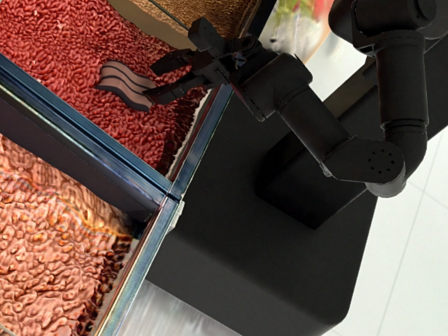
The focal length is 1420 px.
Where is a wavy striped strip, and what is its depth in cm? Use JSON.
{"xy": [118, 72], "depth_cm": 281.7}
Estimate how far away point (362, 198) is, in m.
3.507
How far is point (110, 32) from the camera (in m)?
2.913
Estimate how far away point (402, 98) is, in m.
2.494
